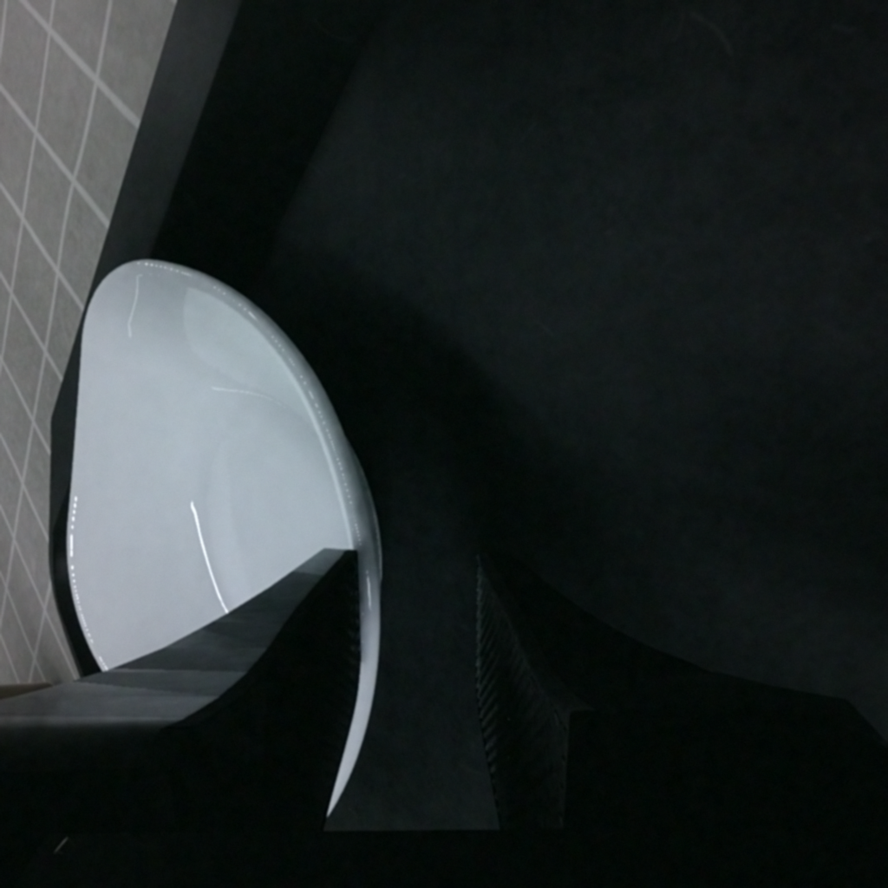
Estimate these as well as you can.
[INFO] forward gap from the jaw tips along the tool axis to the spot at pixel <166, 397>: 8.0 cm
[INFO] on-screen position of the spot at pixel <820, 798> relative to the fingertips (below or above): below
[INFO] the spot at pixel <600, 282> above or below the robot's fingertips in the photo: above
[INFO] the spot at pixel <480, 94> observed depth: 12.6 cm
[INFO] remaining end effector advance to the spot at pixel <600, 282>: 1.1 cm
